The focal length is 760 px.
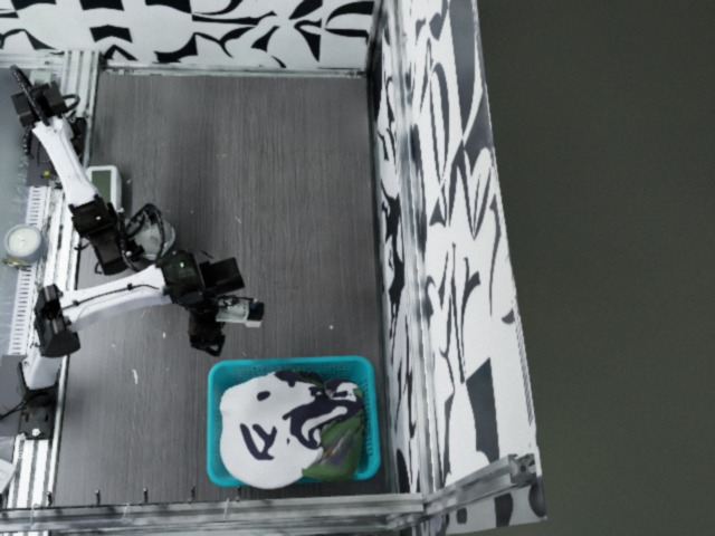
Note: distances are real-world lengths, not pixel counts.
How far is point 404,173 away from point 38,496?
3.360ft

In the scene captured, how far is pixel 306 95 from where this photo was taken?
2.04 metres

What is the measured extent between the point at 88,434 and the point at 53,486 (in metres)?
0.12

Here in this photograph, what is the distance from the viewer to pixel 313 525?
1.68m

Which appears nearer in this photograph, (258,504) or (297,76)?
(258,504)

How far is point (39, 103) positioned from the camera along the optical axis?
151.4 centimetres

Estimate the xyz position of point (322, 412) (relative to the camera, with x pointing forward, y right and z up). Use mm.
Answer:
(1627, -75, -310)

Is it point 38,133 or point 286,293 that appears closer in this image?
point 38,133

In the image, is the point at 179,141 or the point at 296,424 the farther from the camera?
the point at 179,141

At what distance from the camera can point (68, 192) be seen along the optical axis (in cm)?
152.0

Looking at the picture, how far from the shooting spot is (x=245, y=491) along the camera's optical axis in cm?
164.7

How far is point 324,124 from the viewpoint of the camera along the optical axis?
200.9cm

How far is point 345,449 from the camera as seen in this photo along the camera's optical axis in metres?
1.59

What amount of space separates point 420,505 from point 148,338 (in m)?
0.81

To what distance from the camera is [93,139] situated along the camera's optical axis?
193.4 centimetres

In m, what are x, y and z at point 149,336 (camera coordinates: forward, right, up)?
(1.756, -0.482, -0.159)

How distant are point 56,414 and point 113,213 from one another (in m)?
0.47
